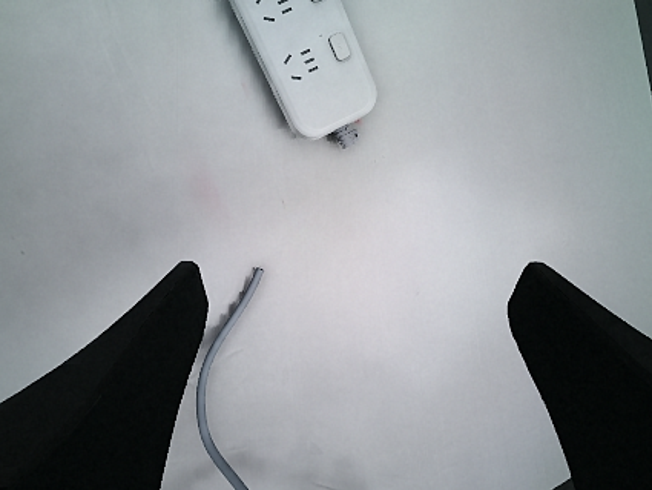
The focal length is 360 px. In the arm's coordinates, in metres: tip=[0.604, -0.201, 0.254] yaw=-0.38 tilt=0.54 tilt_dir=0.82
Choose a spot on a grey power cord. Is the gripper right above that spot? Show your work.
Grey power cord: pixel (224, 470)
Spot straight below the gripper: (293, 225)
Gap right in the picture: about -0.061 m
Gap up in the picture: about -0.172 m
Picture right, in the arm's axes = (cos(yaw), sin(yaw)) = (cos(-0.38), sin(-0.38)) = (0.929, -0.371)
Picture up, in the arm's axes = (-sin(yaw), cos(yaw)) = (0.371, 0.929)
Move = gap right * picture right + gap up * picture up = -0.061 * (0.929, -0.371) + (-0.172) * (0.371, 0.929) = (-0.120, -0.137) m
Target = tip + move = (0.604, -0.201) + (-0.120, -0.137) = (0.484, -0.338) m
Distance to move = sqrt((-0.120)^2 + (-0.137)^2) = 0.182 m
Lined up (within 0.02 m)? 0.182 >= 0.02, so no
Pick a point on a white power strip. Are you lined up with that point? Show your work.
White power strip: pixel (302, 63)
Spot straight below the gripper: (293, 225)
Gap right in the picture: about 0.006 m
Gap up in the picture: about 0.120 m
Picture right, in the arm's axes = (cos(yaw), sin(yaw)) = (cos(-0.38), sin(-0.38)) = (0.929, -0.371)
Picture up, in the arm's axes = (-sin(yaw), cos(yaw)) = (0.371, 0.929)
Move = gap right * picture right + gap up * picture up = 0.006 * (0.929, -0.371) + 0.120 * (0.371, 0.929) = (0.050, 0.109) m
Target = tip + move = (0.604, -0.201) + (0.050, 0.109) = (0.654, -0.092) m
Distance to move = sqrt(0.050^2 + 0.109^2) = 0.120 m
Lined up (within 0.02 m)? 0.120 >= 0.02, so no
